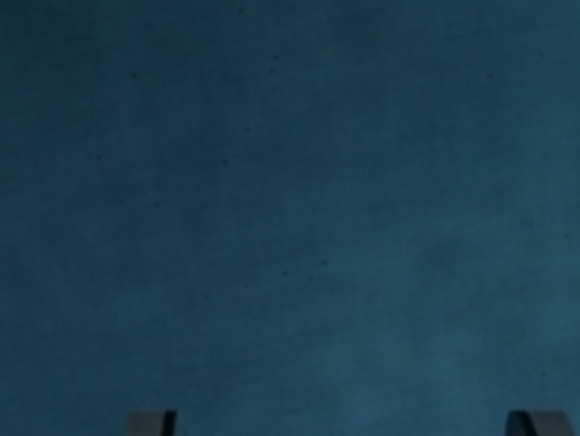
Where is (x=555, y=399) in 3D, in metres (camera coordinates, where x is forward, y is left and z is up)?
(0.254, -0.067, -0.045)

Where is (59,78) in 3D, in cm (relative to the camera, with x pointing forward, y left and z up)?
(18.9, 4.5, 2.8)

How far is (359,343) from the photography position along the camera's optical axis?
0.767 ft

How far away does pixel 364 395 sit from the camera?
241 millimetres

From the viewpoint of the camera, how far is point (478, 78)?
0.207 meters

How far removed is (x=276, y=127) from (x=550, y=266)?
7.7 cm

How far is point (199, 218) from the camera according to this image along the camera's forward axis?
0.210m

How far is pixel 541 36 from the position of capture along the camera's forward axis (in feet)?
0.673

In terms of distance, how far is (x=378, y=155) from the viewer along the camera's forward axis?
211mm

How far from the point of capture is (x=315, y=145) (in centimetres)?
20.7

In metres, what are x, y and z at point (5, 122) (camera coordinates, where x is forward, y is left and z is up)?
(0.191, 0.056, 0.019)

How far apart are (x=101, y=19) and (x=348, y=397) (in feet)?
0.362

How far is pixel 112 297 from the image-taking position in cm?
21.5

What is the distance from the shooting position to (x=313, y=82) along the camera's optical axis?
0.200 meters
